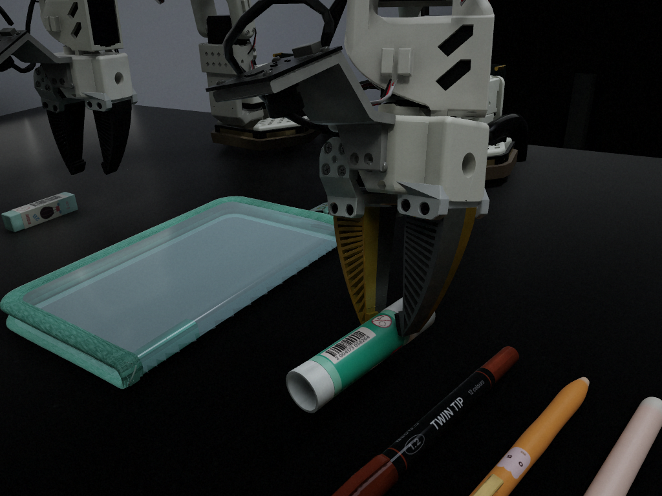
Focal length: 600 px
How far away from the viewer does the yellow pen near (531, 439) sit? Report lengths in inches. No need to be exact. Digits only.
9

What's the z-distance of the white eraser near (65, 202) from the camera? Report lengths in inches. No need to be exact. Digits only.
21

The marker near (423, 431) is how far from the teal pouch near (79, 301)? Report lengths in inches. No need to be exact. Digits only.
9

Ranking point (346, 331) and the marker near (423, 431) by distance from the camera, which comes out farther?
point (346, 331)

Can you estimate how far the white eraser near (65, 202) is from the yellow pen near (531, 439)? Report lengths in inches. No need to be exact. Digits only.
17

